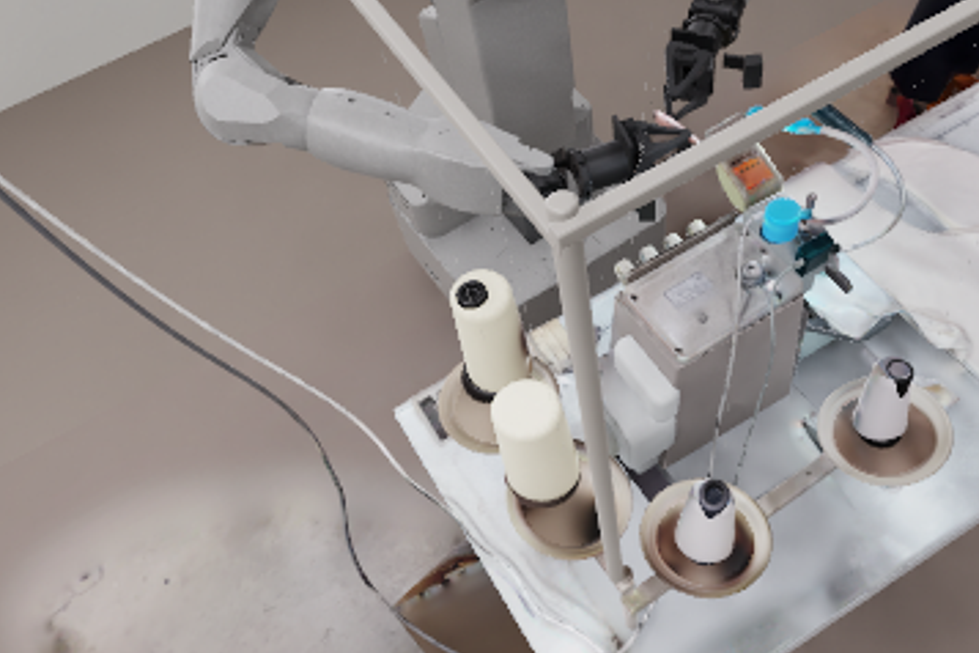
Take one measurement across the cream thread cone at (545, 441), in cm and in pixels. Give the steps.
Actual span ~ 6.7 cm
Endpoints: (499, 451), (572, 436)
Span in pixels = sqrt((572 - 499)**2 + (451 - 436)**2) = 75 px
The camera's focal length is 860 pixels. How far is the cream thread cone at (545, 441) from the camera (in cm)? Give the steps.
Distance = focal length * actual span / span in pixels = 860 * 6.7 / 75 = 76.8 cm
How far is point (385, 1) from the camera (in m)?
2.809
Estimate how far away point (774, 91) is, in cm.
243.5
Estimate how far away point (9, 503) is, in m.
2.031
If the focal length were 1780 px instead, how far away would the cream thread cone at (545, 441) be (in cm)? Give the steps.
Distance = focal length * actual span / span in pixels = 1780 * 6.7 / 75 = 159.0 cm
